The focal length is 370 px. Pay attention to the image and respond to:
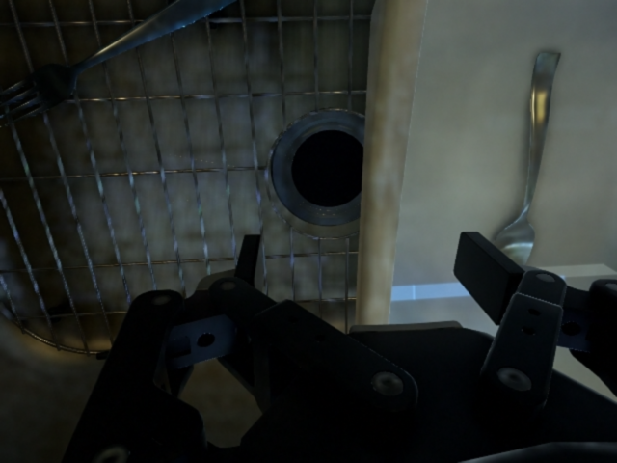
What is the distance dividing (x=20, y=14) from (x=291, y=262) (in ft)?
0.950

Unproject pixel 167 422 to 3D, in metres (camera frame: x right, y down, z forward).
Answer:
(-0.027, 0.036, 0.069)

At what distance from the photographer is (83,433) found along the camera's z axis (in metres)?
0.066

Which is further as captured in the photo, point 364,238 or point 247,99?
point 247,99

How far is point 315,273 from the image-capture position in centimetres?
39.7

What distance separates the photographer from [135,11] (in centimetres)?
28.4

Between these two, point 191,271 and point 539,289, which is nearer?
point 539,289

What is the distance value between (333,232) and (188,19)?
0.225 meters

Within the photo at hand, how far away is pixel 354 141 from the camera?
348mm

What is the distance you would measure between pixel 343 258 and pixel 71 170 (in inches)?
10.71

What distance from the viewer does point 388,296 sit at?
0.162 m

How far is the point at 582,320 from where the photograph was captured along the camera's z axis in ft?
0.370

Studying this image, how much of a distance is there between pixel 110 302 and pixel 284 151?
0.240 metres

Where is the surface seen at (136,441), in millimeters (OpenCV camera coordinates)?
(-30, 37, 64)

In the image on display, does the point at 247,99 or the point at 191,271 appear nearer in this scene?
the point at 247,99

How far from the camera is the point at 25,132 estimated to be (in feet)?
1.034

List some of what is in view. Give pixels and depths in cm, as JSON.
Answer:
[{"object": "fork", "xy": [181, 13], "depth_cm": 26.3}, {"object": "metal sink grid", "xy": [50, 313], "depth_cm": 36.2}]

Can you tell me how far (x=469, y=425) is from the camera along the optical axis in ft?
0.232
